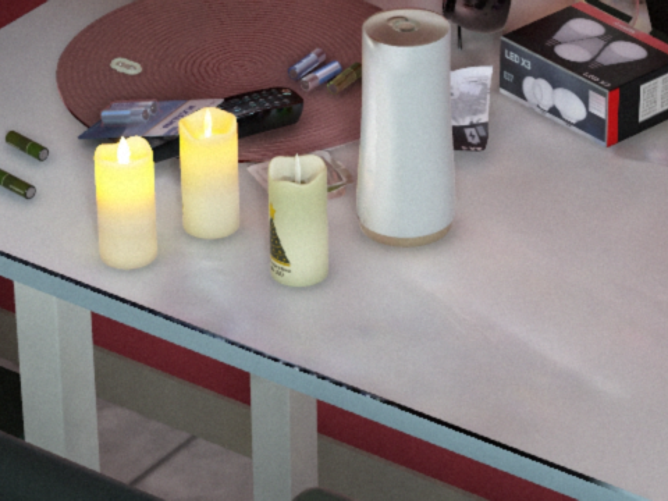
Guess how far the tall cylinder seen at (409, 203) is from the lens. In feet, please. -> ~10.1 feet
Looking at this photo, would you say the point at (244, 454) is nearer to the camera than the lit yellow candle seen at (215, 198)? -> nope
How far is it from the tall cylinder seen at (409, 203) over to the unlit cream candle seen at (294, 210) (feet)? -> ~0.4 feet
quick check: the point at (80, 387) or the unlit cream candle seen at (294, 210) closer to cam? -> the unlit cream candle seen at (294, 210)
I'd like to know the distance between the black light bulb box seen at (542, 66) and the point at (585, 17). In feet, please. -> ~0.3 feet
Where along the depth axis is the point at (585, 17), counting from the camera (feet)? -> ~10.9 feet
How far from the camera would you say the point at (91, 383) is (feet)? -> ~11.4 feet
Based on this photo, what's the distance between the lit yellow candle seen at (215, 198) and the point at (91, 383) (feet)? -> ~1.5 feet
